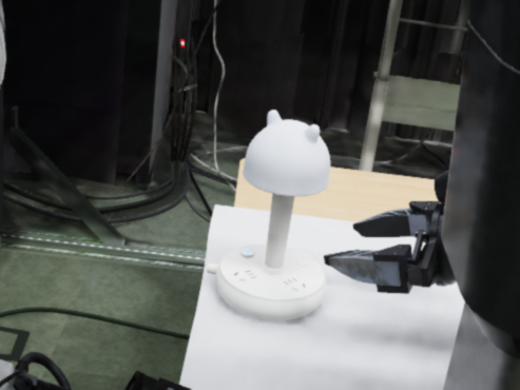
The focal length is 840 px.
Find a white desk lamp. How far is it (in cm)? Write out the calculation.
Pixel: (268, 283)
Opposite edges: (253, 317), (318, 126)
Size in pixels = √((318 − 253)² + (317 − 126)²) = 202 px
Actual size ≈ 20.7 cm
Distance = focal length × actual size ÷ size in pixels = 840 × 20.7 ÷ 202 = 86.1 cm
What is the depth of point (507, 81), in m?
0.359
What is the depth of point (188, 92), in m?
2.563
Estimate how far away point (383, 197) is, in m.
1.245
